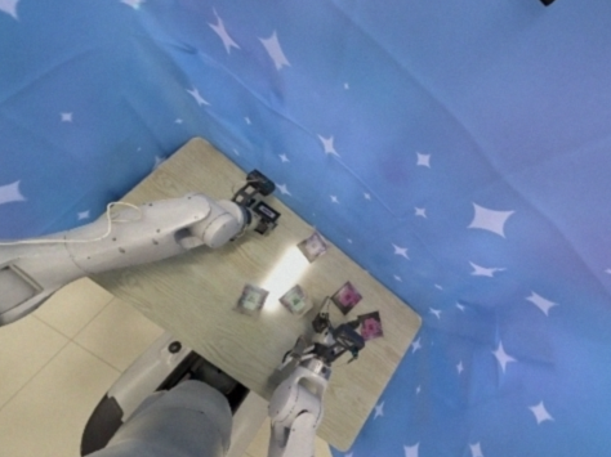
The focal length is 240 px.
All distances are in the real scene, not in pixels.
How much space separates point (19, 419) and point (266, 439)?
112.0 cm

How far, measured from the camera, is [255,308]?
74.2 centimetres

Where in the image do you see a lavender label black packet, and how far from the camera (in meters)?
(313, 245), 0.804 meters

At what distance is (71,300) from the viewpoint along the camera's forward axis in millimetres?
1377

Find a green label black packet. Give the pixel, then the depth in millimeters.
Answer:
[255,303], 746 millimeters

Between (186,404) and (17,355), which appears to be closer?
(186,404)

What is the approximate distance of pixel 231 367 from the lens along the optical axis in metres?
0.704

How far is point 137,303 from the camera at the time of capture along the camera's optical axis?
724 mm

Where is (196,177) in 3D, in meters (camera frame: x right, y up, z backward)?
(-0.313, 0.150, -0.823)

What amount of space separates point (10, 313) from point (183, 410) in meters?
0.327

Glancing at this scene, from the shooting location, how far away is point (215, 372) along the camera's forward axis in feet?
3.676

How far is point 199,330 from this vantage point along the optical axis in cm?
72.0

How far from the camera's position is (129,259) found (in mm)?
468

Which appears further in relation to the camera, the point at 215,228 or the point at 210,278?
the point at 210,278

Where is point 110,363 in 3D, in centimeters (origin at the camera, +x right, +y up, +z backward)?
(-94.7, -69.9, -132.2)

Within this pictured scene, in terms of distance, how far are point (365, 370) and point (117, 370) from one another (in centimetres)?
129.5

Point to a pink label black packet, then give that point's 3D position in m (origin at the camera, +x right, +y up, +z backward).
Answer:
(349, 296), at (0.169, -0.238, -0.777)

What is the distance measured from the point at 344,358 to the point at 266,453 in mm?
1045

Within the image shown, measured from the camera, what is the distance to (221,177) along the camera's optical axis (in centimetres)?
83.1

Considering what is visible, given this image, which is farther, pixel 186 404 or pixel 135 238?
pixel 186 404
